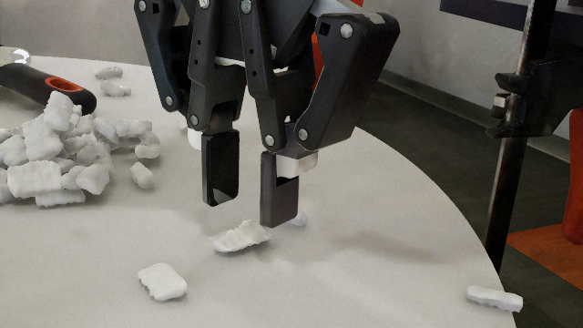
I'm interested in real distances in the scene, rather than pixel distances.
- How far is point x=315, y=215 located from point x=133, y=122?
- 15.7 centimetres
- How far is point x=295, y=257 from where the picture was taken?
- 29.6 centimetres
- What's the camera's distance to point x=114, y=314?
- 24.5 centimetres
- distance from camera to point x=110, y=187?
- 36.9 centimetres
